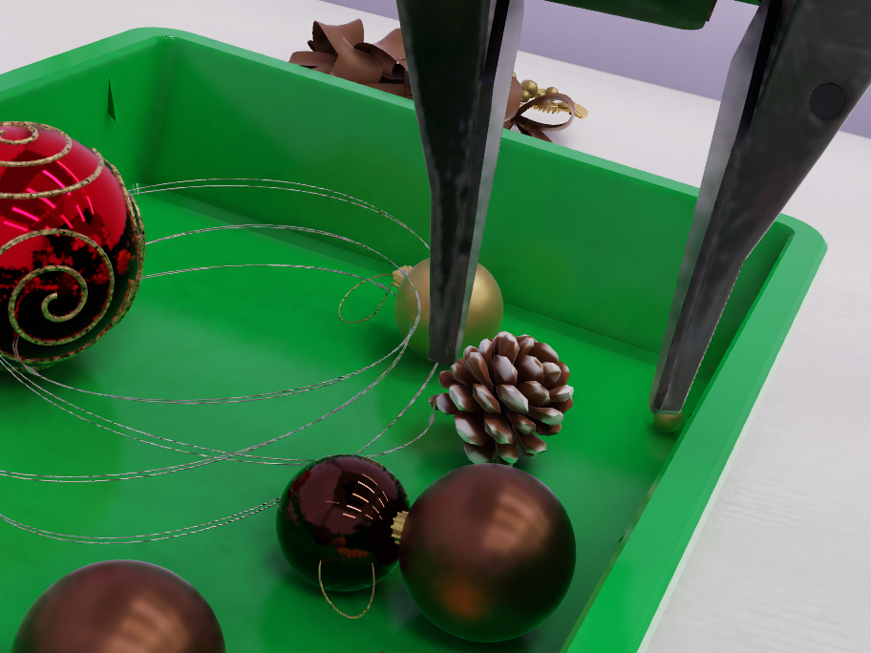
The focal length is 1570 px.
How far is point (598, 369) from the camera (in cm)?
49.5
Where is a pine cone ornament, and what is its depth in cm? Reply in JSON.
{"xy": [498, 393], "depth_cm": 41.7}
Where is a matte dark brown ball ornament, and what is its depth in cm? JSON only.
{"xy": [516, 561], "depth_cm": 33.6}
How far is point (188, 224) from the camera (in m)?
0.533
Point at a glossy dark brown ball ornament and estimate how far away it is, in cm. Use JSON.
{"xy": [339, 522], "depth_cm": 34.7}
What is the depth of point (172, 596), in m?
0.288
